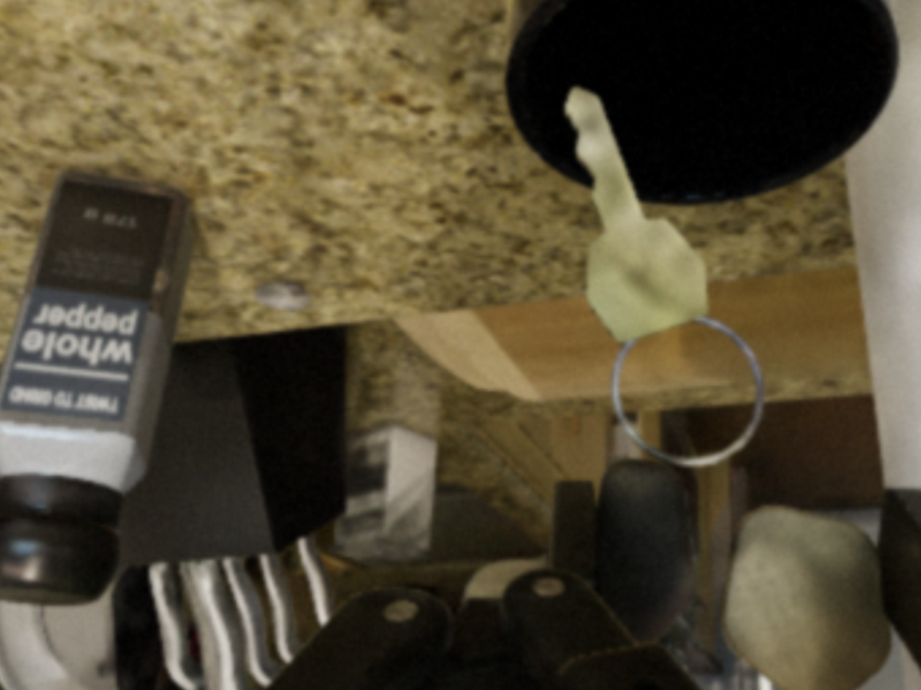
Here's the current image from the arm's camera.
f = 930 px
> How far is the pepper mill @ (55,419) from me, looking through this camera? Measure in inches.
14 in
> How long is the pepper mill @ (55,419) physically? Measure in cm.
13 cm
